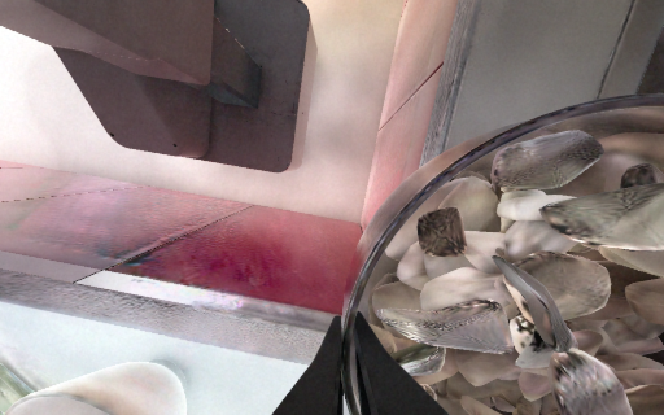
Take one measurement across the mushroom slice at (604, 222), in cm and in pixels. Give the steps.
True span ≈ 1.3 cm
Opposite edges: (600, 193), (609, 247)
Apparent span = √((609 − 600)² + (247 − 193)²) = 55 px
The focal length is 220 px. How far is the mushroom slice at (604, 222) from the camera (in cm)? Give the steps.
Distance from the camera = focal length × true span / apparent span = 220 × 1.3 / 55 = 5.2 cm
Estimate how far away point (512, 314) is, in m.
0.075
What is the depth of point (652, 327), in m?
0.109
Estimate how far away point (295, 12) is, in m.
0.643
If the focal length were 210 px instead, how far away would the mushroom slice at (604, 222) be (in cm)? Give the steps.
Distance from the camera = focal length × true span / apparent span = 210 × 1.3 / 55 = 5.0 cm
